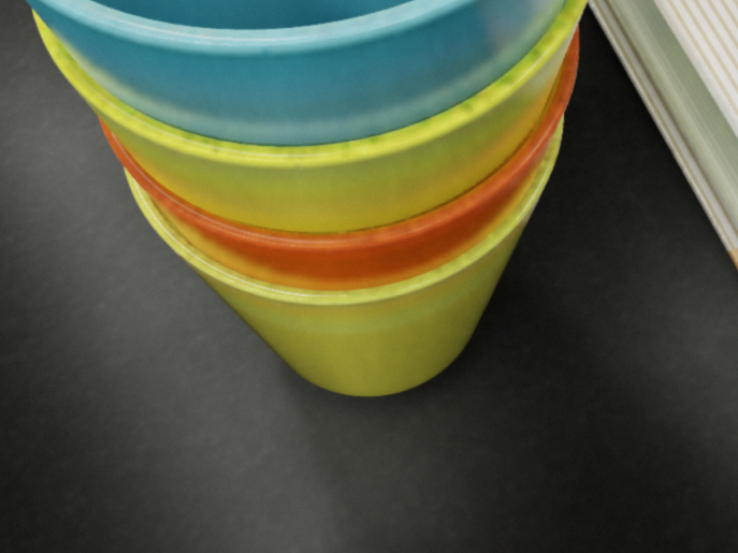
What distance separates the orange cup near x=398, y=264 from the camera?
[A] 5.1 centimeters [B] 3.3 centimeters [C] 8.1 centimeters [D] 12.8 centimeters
[D]
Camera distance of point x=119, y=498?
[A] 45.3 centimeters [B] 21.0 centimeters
[B]
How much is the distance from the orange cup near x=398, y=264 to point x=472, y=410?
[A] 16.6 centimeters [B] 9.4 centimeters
[B]
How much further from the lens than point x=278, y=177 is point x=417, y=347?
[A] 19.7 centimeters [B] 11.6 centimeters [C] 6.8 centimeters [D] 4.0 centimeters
[C]
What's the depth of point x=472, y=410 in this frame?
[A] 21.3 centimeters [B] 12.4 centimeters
[A]
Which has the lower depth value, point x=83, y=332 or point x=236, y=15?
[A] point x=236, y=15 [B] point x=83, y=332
[A]
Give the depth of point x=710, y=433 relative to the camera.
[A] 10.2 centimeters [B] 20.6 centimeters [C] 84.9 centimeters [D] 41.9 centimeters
[B]
